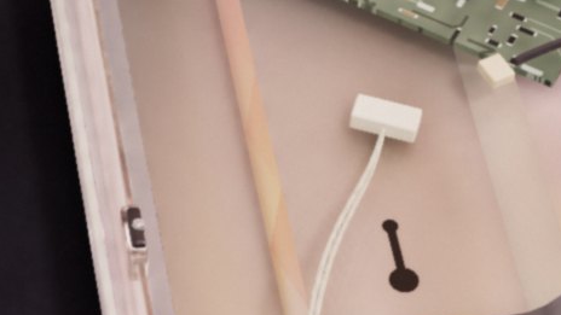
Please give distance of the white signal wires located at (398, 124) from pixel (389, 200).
1.5 cm
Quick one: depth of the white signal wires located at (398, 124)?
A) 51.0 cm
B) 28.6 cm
A
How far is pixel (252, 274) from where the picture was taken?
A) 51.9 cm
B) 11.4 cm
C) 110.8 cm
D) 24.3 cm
A
